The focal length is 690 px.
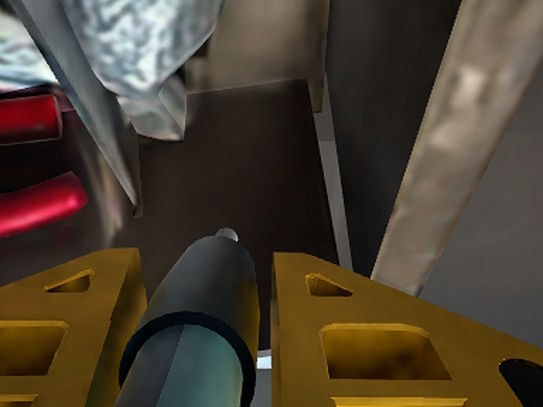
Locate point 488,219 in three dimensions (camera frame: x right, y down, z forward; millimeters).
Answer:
(401, 30, 1298)

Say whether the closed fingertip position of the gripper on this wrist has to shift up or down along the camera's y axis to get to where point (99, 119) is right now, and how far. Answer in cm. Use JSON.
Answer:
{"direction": "up", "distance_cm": 3.9}

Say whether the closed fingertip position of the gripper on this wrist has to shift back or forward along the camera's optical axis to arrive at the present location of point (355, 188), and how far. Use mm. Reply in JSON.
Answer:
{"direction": "forward", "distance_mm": 140}

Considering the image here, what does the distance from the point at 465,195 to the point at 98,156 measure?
17.1cm

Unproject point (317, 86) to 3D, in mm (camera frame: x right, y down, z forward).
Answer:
(21, -52, 312)

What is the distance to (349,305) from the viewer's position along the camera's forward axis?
2.91 inches

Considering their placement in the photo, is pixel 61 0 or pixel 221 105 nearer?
pixel 61 0

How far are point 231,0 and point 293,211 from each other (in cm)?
8.7

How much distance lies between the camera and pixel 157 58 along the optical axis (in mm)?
238

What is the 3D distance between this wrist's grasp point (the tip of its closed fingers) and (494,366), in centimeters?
4.3

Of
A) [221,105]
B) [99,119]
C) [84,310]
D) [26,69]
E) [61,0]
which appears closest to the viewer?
[84,310]

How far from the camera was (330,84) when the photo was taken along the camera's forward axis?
0.285m

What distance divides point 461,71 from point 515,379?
7.8cm

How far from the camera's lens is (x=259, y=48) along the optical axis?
28.5 centimetres

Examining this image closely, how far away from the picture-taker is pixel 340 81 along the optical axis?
25.6 cm

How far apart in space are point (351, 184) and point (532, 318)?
1.675 meters

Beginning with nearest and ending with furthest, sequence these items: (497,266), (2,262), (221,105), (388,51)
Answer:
1. (388,51)
2. (2,262)
3. (221,105)
4. (497,266)

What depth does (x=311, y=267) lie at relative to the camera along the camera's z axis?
8.3 cm

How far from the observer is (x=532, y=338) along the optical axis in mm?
1905

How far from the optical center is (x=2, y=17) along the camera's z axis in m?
0.227

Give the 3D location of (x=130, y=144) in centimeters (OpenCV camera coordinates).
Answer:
(-5.6, -2.3, 27.3)

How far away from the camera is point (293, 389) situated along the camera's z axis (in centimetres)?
5.9

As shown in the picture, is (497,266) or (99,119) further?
(497,266)

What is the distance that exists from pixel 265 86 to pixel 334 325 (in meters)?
0.242

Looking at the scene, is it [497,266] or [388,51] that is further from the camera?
[497,266]

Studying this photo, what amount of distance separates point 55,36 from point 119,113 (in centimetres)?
7.1

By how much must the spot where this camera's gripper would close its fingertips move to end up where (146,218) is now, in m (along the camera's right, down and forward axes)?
(-0.043, -0.005, 0.187)
